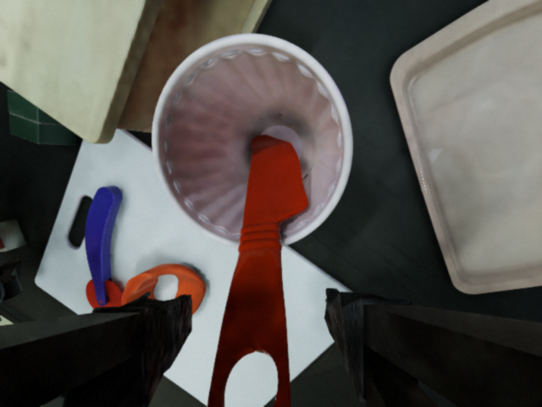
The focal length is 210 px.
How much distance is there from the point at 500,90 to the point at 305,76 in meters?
0.176

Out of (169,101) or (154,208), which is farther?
(154,208)

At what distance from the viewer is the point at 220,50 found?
96mm

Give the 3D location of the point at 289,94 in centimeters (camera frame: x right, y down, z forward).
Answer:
(1.2, -7.1, 14.0)

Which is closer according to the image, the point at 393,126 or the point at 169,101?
the point at 169,101

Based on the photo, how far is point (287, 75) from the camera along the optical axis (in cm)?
11.1

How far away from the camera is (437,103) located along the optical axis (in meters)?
0.174

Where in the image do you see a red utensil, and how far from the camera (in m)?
(277, 165), 0.157 m

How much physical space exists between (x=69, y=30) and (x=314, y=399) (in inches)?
16.04

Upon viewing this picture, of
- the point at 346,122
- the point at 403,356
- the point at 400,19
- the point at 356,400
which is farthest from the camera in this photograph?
the point at 356,400

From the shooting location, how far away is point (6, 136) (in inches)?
10.37

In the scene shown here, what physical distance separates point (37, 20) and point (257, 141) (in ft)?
0.464

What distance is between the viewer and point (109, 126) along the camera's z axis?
11.8 centimetres

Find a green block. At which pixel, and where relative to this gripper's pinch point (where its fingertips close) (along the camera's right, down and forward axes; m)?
(23, 126), offset (-0.239, -0.113, 0.128)

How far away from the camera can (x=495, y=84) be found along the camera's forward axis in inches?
6.44

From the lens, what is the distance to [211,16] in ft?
0.471

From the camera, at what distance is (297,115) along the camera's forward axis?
0.595 feet

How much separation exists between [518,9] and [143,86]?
25.4cm

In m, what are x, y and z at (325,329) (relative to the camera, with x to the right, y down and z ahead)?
(0.061, 0.141, 0.241)
